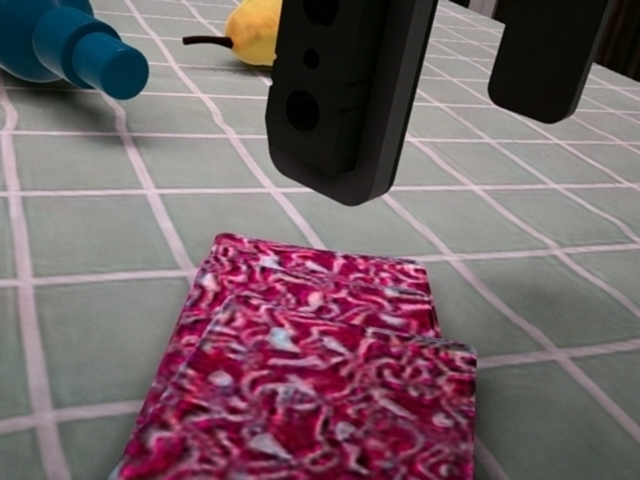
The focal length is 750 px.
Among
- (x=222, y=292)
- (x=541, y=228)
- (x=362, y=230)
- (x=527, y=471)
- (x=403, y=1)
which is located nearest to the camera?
(x=403, y=1)

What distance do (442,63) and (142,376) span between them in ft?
1.125

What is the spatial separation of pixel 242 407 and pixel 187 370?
14 millimetres

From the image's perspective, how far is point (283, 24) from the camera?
0.111 metres

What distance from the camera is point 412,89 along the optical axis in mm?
115

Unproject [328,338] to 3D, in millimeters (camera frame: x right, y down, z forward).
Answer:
(2, 21, 162)

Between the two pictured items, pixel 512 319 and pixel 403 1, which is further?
pixel 512 319

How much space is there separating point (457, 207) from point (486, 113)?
0.416 ft

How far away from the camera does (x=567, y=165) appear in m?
0.313

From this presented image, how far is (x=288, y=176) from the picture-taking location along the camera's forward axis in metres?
0.128

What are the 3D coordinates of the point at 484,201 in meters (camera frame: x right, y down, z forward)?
(0.058, -0.014, 0.262)

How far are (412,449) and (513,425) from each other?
0.102 feet

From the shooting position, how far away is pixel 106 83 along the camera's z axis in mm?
242

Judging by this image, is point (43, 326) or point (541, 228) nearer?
point (43, 326)

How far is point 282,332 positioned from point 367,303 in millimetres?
27

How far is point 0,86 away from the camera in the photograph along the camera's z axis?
28.5cm

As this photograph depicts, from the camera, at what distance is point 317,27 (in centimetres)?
10.7

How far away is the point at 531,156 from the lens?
12.42 inches

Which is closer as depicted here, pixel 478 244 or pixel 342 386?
pixel 342 386

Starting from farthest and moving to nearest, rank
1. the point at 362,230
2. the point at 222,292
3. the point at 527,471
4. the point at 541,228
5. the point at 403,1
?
the point at 541,228 > the point at 362,230 > the point at 222,292 > the point at 527,471 > the point at 403,1

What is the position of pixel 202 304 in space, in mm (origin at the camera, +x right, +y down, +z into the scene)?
(-26, 14, 166)

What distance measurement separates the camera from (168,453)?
0.403ft

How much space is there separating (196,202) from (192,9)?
0.922ft
